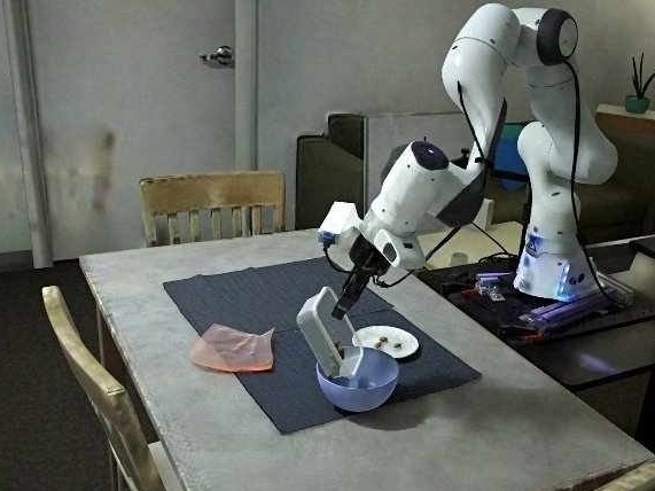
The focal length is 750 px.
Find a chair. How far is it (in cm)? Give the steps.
Pixel: (153, 196)
Endpoints: (142, 213), (285, 196)
Span in pixels = √((285 - 142)² + (213 - 196)²) = 144 px
Real span ≈ 42.0 cm
Distance = focal length × real span / span in pixels = 750 × 42.0 / 144 = 218.8 cm
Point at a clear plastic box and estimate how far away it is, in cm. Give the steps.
Pixel: (321, 345)
Endpoints: (310, 298), (353, 377)
Span in pixels = √((353 - 310)² + (377 - 298)²) = 90 px
Real span ≈ 15.8 cm
Distance = focal length × real span / span in pixels = 750 × 15.8 / 90 = 131.7 cm
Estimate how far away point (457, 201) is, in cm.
128.1
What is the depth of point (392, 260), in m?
1.226
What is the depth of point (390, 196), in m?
1.217
